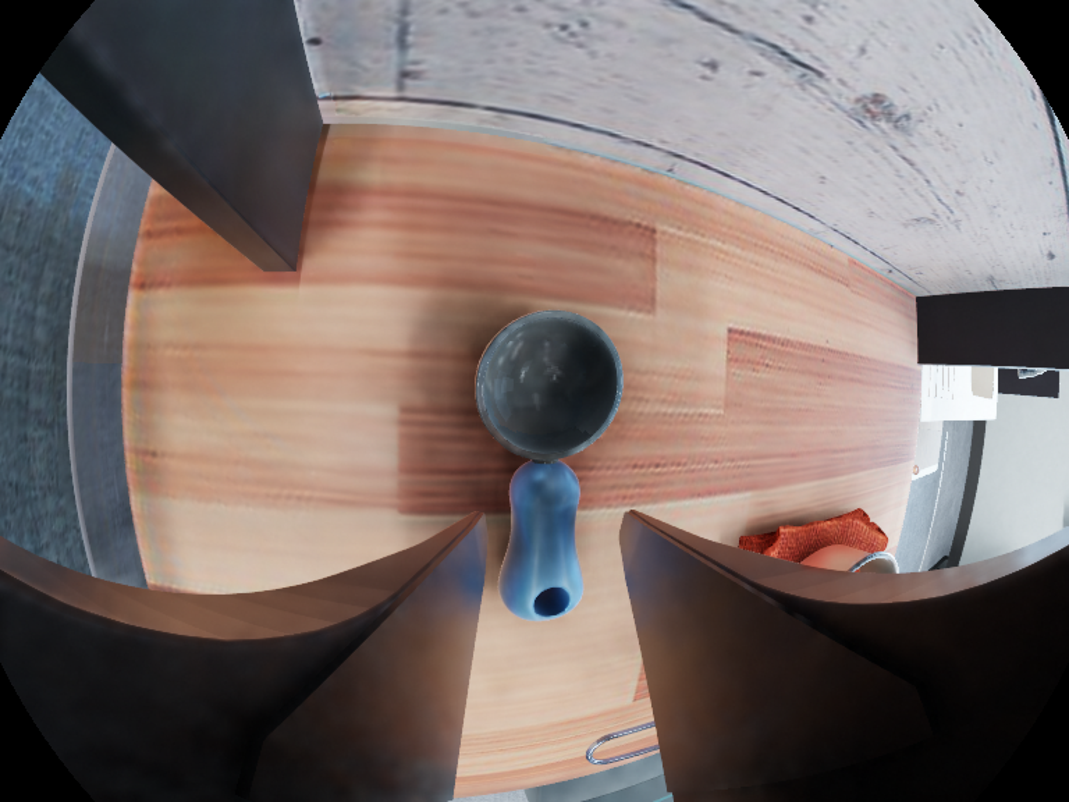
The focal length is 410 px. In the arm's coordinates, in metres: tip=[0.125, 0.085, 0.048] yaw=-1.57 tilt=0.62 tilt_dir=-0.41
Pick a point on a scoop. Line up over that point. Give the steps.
Scoop: at (564, 405)
Where the gripper would land: (545, 513)
Error right in the picture ≈ 0.005 m
Error up in the picture ≈ 0.031 m
Picture right, in the arm's axes = (cos(yaw), sin(yaw)) = (cos(-1.57), sin(-1.57)) = (0.001, -1.000)
Picture up, in the arm's axes = (-sin(yaw), cos(yaw)) = (1.000, 0.001)
Move = error right * picture right + error up * picture up = 0.005 * (0.001, -1.000) + 0.031 * (1.000, 0.001) = (0.031, -0.005) m
Target = tip + move = (0.125, 0.085) + (0.031, -0.005) = (0.156, 0.080) m
Length of the move = sqrt(0.031^2 + (-0.005)^2) = 0.031 m
Already lined up (within 0.02 m)? 0.031 >= 0.02, so no
